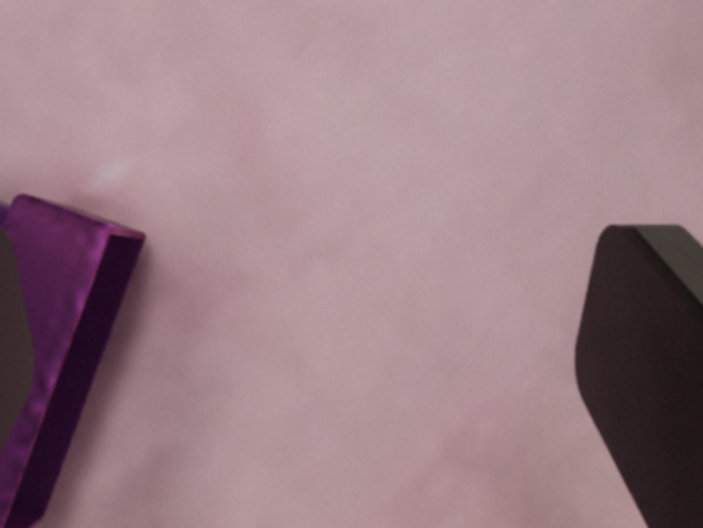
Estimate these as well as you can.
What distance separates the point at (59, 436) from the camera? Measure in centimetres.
15.8
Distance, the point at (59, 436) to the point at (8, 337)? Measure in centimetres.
8.6
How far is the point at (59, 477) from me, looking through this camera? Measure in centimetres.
16.0
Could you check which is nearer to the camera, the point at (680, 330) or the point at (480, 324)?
point at (680, 330)
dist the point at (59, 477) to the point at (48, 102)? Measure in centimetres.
8.0
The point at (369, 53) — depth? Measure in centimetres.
16.3
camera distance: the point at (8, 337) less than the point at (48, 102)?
Yes.
